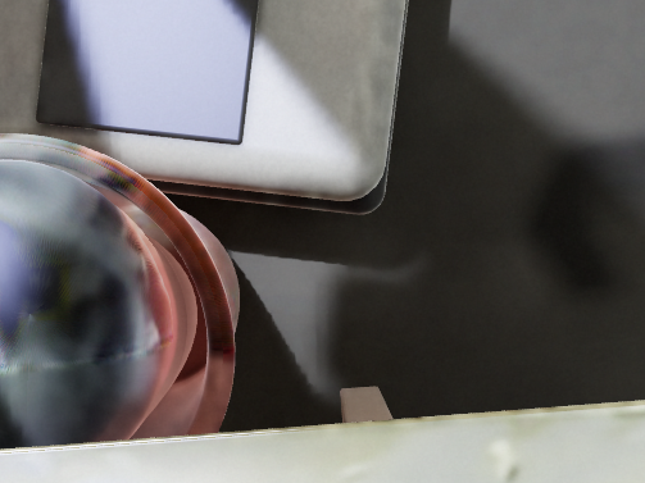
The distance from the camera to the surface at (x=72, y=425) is 548mm.
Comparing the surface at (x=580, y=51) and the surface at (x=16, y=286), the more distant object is the surface at (x=580, y=51).
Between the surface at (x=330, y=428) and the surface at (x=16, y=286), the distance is 330mm.
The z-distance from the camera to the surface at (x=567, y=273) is 1078mm.
